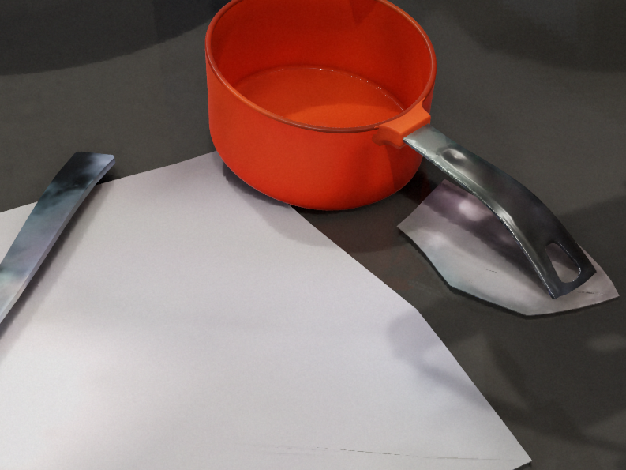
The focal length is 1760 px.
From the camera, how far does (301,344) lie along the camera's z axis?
0.501 m

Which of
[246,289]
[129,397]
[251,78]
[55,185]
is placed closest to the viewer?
[129,397]

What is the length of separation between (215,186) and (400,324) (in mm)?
93

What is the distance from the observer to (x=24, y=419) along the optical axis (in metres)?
0.481

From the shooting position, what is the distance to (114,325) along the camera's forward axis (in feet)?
1.685

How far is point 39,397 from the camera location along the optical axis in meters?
0.488

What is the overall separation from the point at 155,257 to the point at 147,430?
0.079 meters

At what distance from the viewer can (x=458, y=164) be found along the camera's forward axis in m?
0.528

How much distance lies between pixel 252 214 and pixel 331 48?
0.249 ft

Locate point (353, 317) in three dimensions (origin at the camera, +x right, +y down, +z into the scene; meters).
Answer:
(0.012, 0.024, 0.509)

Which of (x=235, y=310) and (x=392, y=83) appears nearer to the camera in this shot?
(x=235, y=310)

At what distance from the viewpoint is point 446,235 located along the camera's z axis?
1.765ft

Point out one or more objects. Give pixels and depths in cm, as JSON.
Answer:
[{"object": "red measuring cup", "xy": [310, 134], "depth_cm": 53.3}]

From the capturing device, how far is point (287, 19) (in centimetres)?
58.9

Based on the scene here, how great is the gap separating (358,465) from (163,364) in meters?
0.070

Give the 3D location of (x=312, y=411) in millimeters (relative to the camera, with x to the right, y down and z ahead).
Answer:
(0, 48, 477)

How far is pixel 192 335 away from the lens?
50.8 cm

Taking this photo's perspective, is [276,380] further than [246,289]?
No
